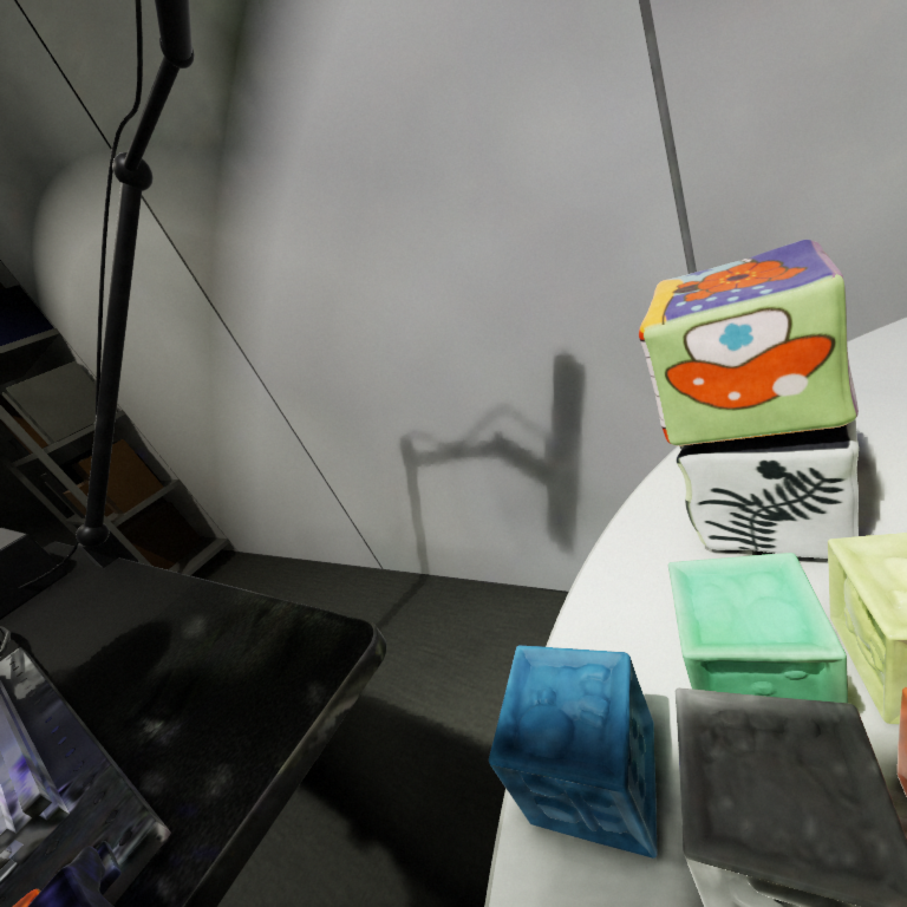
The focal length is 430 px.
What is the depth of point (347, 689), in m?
0.275
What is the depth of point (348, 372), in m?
1.156
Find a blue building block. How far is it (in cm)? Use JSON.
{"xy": [602, 741], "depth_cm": 16.6}
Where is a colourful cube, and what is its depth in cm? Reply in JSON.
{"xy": [712, 352], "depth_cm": 20.7}
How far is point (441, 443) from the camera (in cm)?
114.0
